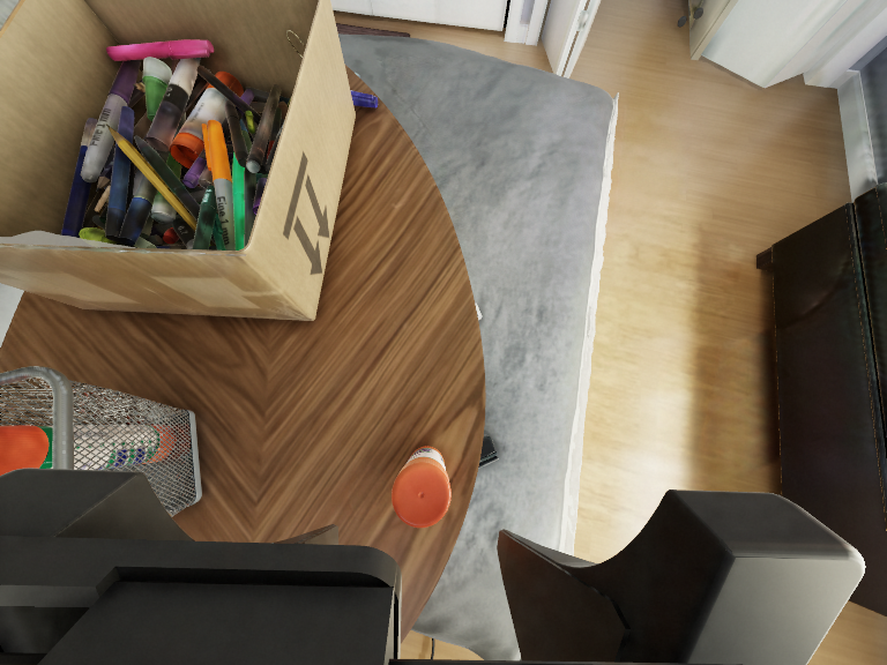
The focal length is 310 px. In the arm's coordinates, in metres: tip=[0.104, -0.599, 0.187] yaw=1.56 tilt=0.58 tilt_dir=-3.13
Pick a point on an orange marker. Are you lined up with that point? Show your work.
Orange marker: at (214, 137)
Going straight down, the gripper lands at: (425, 489)
Offset right in the picture: about -0.177 m
Offset up in the picture: about 0.255 m
Picture right, in the arm's axes = (cos(yaw), sin(yaw)) = (cos(1.56), sin(1.56)) = (0.011, 1.000)
Picture up, in the arm's axes = (-sin(yaw), cos(yaw)) = (-1.000, 0.011)
Move = offset right * picture right + offset up * picture up = -0.177 * (0.011, 1.000) + 0.255 * (-1.000, 0.011) = (-0.257, -0.174) m
Goal = tip + move = (0.104, -0.599) + (-0.257, -0.174) = (-0.153, -0.773) m
Distance to move = sqrt((-0.257)^2 + (-0.174)^2) = 0.310 m
Lined up (within 0.02 m)? 0.310 >= 0.02, so no
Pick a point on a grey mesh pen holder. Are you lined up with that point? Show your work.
Grey mesh pen holder: at (64, 436)
Going straight down, the gripper lands at: (425, 489)
Offset right in the picture: about -0.158 m
Offset up in the picture: about 0.036 m
Picture right, in the arm's axes = (cos(yaw), sin(yaw)) = (cos(1.56), sin(1.56)) = (0.011, 1.000)
Picture up, in the arm's axes = (-sin(yaw), cos(yaw)) = (-1.000, 0.011)
Move = offset right * picture right + offset up * picture up = -0.158 * (0.011, 1.000) + 0.036 * (-1.000, 0.011) = (-0.038, -0.158) m
Goal = tip + move = (0.104, -0.599) + (-0.038, -0.158) = (0.066, -0.757) m
Distance to move = sqrt((-0.038)^2 + (-0.158)^2) = 0.163 m
Lined up (within 0.02 m)? 0.163 >= 0.02, so no
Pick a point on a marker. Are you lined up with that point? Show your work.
Marker: at (165, 132)
Going straight down, the gripper lands at: (425, 489)
Offset right in the picture: about -0.217 m
Offset up in the picture: about 0.261 m
Picture right, in the arm's axes = (cos(yaw), sin(yaw)) = (cos(1.56), sin(1.56)) = (0.011, 1.000)
Picture up, in the arm's axes = (-sin(yaw), cos(yaw)) = (-1.000, 0.011)
Move = offset right * picture right + offset up * picture up = -0.217 * (0.011, 1.000) + 0.261 * (-1.000, 0.011) = (-0.263, -0.214) m
Goal = tip + move = (0.104, -0.599) + (-0.263, -0.214) = (-0.159, -0.813) m
Distance to move = sqrt((-0.263)^2 + (-0.214)^2) = 0.339 m
Lined up (within 0.02 m)? 0.339 >= 0.02, so no
